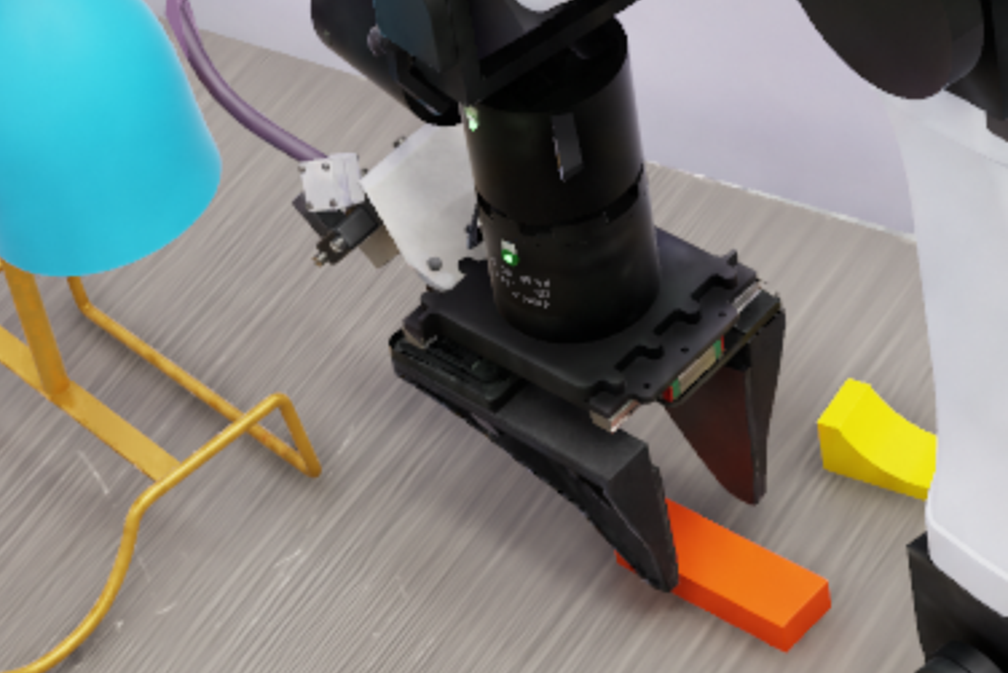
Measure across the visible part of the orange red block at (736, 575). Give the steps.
Real span ≈ 2.9 cm
Edge pixels: (716, 616), (753, 543)
Span in pixels = √((753 − 716)² + (616 − 543)²) = 82 px
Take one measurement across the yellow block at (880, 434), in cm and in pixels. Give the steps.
Real span ≈ 2.8 cm
Edge pixels: (865, 482), (889, 407)
Span in pixels = √((889 − 865)² + (482 − 407)²) = 79 px
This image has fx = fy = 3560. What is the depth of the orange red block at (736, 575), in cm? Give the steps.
Depth = focal length × real span / span in pixels = 3560 × 2.9 / 82 = 125.9 cm
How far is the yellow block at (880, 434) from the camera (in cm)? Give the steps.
Depth = focal length × real span / span in pixels = 3560 × 2.8 / 79 = 126.2 cm
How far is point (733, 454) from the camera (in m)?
1.244
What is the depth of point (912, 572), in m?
1.036
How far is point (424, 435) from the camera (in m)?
1.335
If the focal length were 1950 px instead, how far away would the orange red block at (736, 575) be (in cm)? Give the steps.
Depth = focal length × real span / span in pixels = 1950 × 2.9 / 82 = 69.0 cm
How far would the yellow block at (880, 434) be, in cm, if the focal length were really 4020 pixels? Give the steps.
Depth = focal length × real span / span in pixels = 4020 × 2.8 / 79 = 142.5 cm
